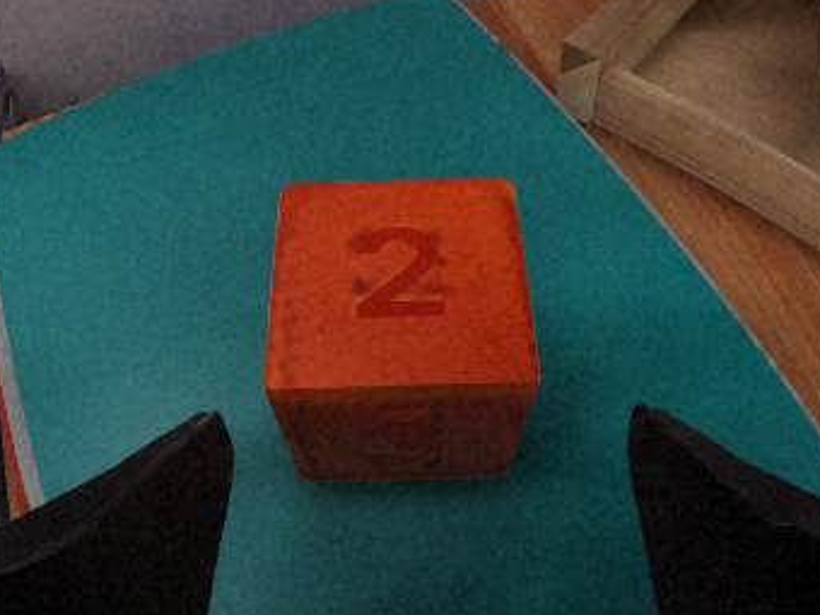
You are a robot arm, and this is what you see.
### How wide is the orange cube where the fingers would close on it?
6.0 centimetres.

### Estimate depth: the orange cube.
15.7 centimetres.

